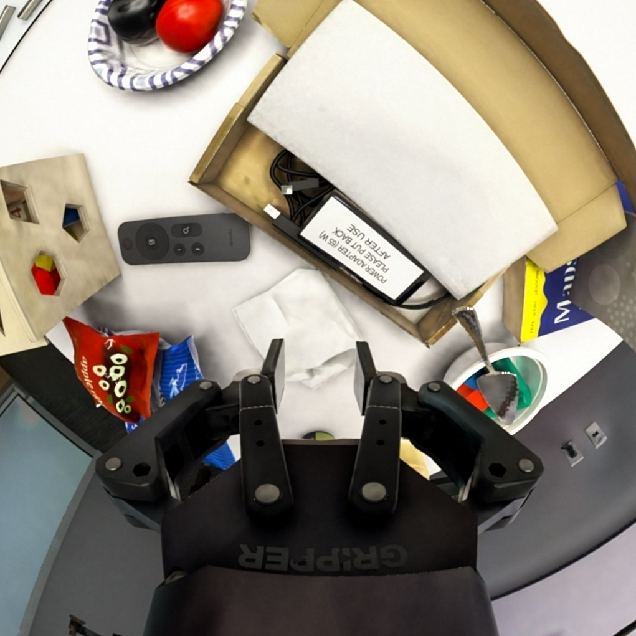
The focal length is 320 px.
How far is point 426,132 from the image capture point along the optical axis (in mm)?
180

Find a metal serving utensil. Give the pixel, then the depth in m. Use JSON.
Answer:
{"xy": [504, 392], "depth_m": 0.309}

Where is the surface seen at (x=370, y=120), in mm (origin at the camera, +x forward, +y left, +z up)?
(182, -35, 132)

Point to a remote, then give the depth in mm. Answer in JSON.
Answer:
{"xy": [166, 242], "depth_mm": 277}

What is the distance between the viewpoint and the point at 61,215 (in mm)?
209

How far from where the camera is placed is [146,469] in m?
0.076

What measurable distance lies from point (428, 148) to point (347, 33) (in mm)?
95

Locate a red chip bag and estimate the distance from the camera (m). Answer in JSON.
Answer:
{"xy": [129, 386], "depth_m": 0.291}

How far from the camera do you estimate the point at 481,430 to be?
90mm

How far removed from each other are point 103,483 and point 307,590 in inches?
2.98

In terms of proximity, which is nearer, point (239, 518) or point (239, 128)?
point (239, 518)

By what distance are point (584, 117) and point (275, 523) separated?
0.917 feet

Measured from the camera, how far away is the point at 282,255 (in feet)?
0.968

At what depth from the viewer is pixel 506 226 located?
0.213 meters

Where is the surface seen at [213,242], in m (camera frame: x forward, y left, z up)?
(0.280, 0.097, 0.070)

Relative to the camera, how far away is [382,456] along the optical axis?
0.078 m

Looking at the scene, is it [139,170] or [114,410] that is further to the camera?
[114,410]

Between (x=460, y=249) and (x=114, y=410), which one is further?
(x=114, y=410)

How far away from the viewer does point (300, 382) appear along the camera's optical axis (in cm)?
36.9

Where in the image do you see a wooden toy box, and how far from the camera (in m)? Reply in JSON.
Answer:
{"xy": [20, 253], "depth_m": 0.164}

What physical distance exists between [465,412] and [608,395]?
167.9 centimetres
